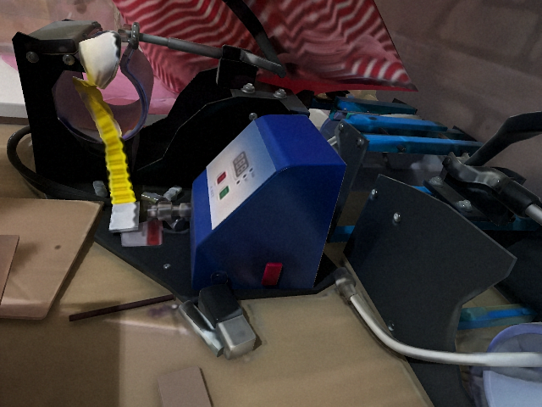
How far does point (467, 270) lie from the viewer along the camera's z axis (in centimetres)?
23.8

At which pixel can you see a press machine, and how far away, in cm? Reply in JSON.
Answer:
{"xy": [482, 214], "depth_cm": 31.7}

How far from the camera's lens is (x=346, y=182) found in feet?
1.20

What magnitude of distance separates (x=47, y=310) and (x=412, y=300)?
0.909ft

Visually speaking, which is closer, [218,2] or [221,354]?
[221,354]

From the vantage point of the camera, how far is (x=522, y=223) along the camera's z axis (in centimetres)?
34.5

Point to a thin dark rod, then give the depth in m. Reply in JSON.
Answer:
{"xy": [145, 302], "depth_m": 0.275}

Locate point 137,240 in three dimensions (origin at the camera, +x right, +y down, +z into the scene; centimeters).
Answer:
(-12.4, 3.4, 32.7)

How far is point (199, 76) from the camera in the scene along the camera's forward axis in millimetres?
478

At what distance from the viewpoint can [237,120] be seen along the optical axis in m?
0.39

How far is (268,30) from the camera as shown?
39.2cm

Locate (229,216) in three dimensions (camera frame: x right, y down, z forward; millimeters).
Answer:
(-30, 10, 259)

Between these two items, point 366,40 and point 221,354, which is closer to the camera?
point 221,354

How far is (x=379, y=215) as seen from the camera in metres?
0.33

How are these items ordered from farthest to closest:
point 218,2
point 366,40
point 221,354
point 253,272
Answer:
point 218,2 > point 366,40 > point 253,272 > point 221,354

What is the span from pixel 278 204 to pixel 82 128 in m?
0.25

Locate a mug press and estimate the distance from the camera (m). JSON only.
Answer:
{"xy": [217, 152], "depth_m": 0.404}

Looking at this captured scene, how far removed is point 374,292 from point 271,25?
300 millimetres

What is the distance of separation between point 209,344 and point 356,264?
177mm

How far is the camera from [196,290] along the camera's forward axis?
0.963 ft
